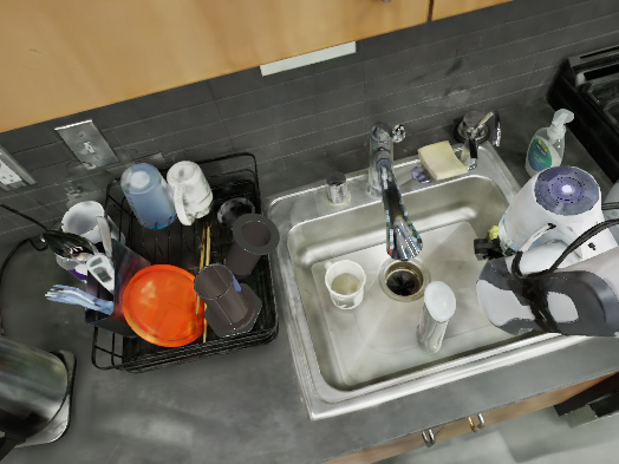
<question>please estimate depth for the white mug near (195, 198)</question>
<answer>Around 889 mm</answer>
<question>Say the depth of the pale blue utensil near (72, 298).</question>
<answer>Around 732 mm</answer>
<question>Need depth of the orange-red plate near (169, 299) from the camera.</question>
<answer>Around 807 mm</answer>
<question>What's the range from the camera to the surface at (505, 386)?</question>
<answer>Around 738 mm</answer>
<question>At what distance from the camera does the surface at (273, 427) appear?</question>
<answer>Around 748 mm</answer>
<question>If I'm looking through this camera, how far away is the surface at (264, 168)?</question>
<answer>Around 1023 mm</answer>
